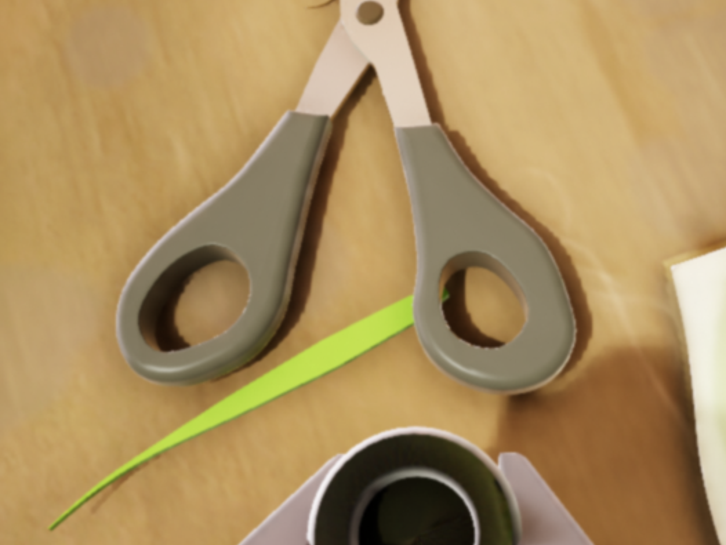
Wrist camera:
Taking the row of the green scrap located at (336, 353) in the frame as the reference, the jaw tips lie below it.
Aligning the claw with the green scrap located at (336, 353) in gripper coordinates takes 2.0 centimeters to the left and 1.4 centimeters down.
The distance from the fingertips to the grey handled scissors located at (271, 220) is 7.6 centimeters.
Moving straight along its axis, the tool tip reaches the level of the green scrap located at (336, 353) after 5.6 centimeters.
